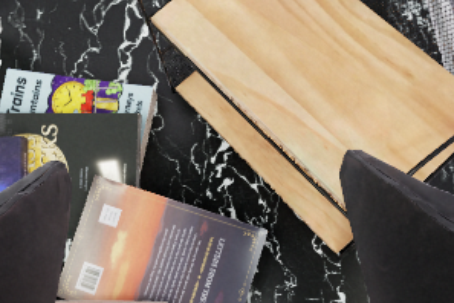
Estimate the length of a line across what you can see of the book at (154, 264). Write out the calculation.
Physical size ≈ 20.8 cm
Opposite edges: (73, 238), (247, 294)
Size in pixels = √((247 - 73)² + (294 - 238)²) = 183 px
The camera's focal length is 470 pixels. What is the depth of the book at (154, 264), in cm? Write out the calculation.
Depth = focal length · physical size / size in pixels = 470 · 20.8 / 183 = 53.4 cm
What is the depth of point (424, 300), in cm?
9.9
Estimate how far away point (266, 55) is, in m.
0.435
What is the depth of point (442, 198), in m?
0.100
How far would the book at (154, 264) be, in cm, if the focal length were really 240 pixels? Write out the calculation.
Depth = focal length · physical size / size in pixels = 240 · 20.8 / 183 = 27.3 cm
